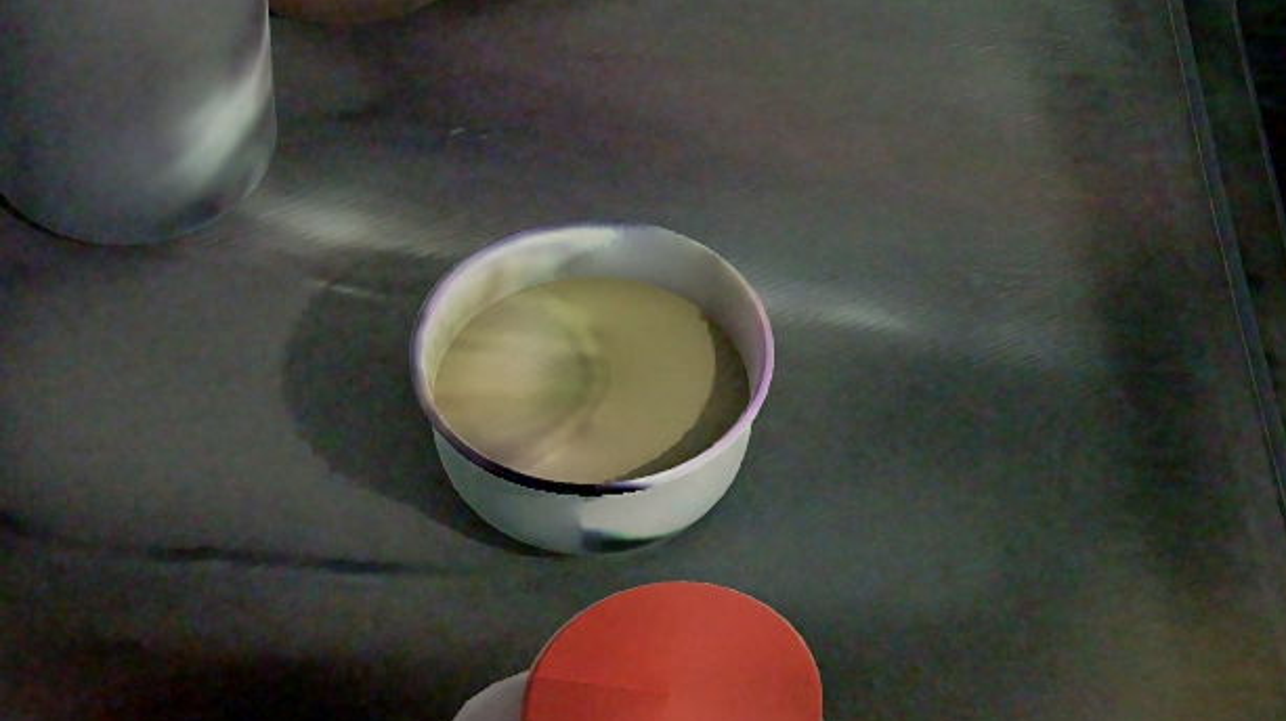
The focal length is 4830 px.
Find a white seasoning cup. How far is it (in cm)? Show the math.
Position in the image: (544, 413)
Edge pixels: (415, 319), (748, 441)
Size in pixels = √((748 - 415)² + (441 - 319)²) = 355 px
Real size ≈ 11.3 cm
Distance = focal length × real size / size in pixels = 4830 × 11.3 / 355 = 153.7 cm
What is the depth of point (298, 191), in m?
1.649
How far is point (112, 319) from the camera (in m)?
1.607
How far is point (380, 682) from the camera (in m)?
1.508
